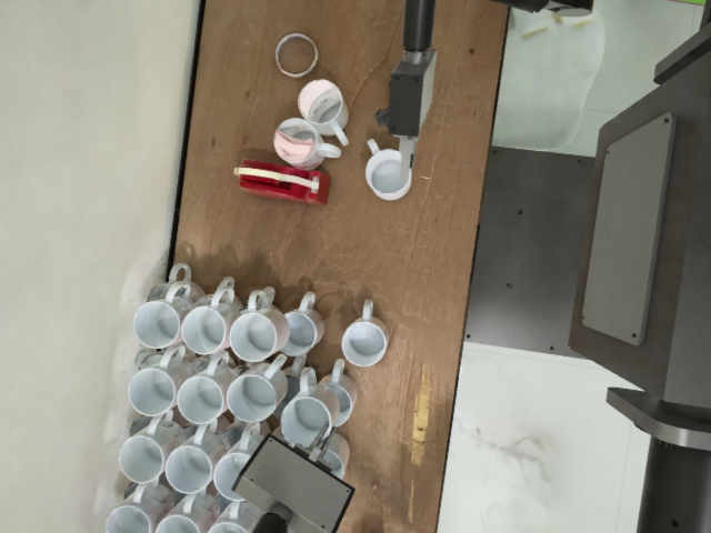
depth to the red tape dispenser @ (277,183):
104.6 cm
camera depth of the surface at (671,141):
50.3 cm
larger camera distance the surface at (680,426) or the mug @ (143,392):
The mug @ (143,392)
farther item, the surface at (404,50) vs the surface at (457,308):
The surface at (457,308)
